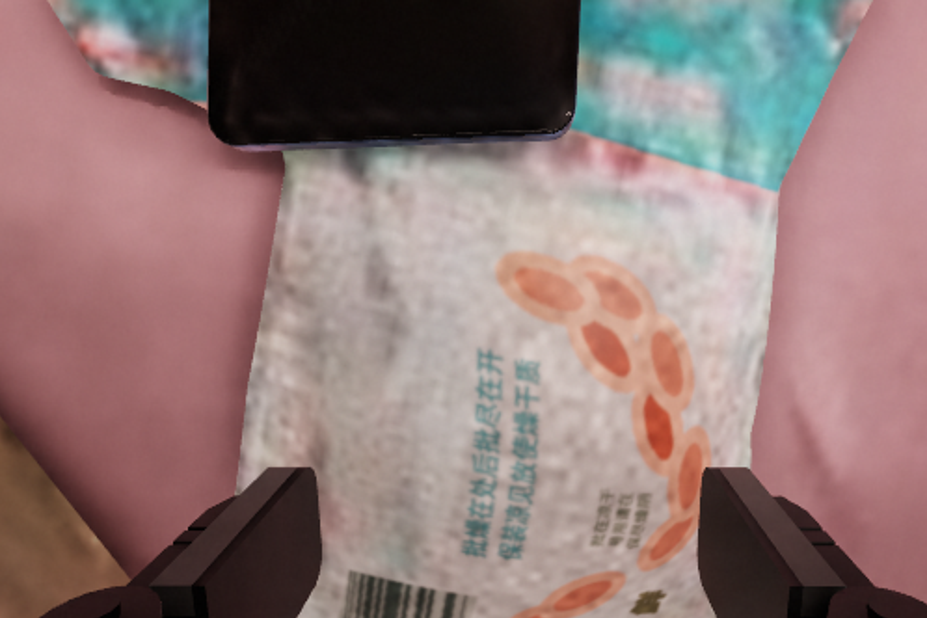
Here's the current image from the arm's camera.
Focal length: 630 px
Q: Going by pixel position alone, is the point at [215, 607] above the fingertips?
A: No.
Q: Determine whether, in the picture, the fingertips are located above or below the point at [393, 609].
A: Above.
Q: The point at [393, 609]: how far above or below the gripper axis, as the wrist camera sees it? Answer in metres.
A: down: 0.045
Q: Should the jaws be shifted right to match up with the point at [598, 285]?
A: Yes.
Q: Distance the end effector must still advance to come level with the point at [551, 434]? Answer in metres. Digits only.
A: 0.027
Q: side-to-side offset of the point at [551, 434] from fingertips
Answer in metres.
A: right: 0.008
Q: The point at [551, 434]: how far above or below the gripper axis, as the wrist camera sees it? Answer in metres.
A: up: 0.005
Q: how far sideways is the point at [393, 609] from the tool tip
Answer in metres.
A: left: 0.030
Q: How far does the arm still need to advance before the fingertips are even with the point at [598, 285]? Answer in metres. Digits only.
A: 0.034
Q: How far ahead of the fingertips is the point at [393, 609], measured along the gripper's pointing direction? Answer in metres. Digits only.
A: 0.037
